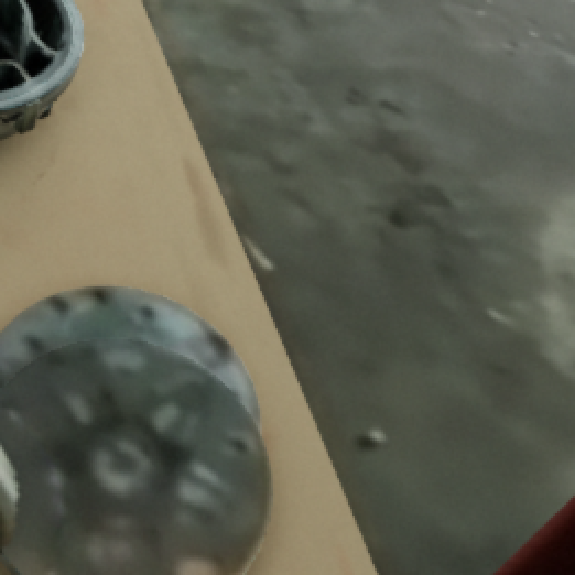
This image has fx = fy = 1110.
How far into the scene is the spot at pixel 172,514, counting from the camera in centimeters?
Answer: 36.0cm
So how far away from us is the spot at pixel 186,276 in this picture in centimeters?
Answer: 42.9cm
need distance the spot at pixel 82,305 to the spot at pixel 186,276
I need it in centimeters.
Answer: 4.6cm
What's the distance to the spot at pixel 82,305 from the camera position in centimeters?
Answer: 40.1cm
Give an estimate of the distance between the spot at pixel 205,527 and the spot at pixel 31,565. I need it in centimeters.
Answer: 5.6cm
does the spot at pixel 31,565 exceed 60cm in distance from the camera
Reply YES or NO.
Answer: NO
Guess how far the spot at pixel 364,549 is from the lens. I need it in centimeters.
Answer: 38.6cm
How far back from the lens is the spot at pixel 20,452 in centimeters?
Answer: 35.5cm
